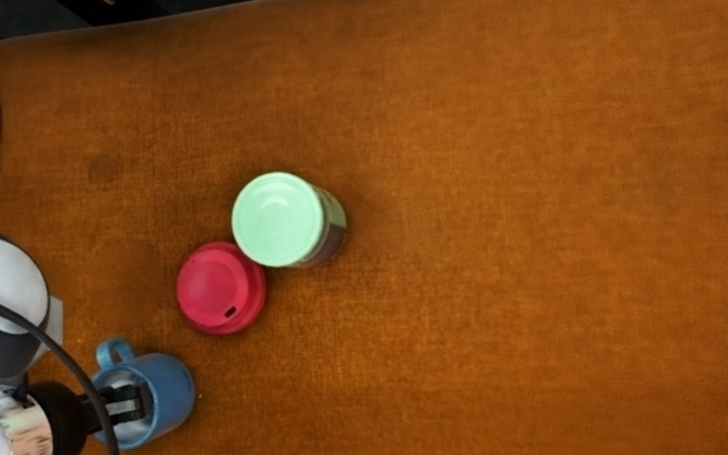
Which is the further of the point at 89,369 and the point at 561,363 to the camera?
the point at 89,369

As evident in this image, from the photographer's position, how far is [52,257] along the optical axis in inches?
34.93

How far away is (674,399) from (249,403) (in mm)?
411

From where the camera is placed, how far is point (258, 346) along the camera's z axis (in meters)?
0.82

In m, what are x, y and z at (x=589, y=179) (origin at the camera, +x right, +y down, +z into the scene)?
(0.213, -0.046, 0.755)

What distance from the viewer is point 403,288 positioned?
79.0 cm

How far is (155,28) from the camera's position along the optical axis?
0.92 metres

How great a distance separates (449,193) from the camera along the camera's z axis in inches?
30.98

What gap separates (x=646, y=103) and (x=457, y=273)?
23.9 centimetres

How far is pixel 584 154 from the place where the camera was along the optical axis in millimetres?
759

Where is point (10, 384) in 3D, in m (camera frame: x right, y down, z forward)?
(-0.270, 0.120, 0.602)

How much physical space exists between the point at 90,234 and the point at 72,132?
12.1cm

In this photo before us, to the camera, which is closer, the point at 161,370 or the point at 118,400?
the point at 118,400

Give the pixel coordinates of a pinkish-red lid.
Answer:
(228,300)

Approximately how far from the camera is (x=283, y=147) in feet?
2.72

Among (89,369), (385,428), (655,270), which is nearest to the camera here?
(655,270)

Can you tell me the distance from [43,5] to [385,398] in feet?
3.61

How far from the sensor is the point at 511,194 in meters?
0.77
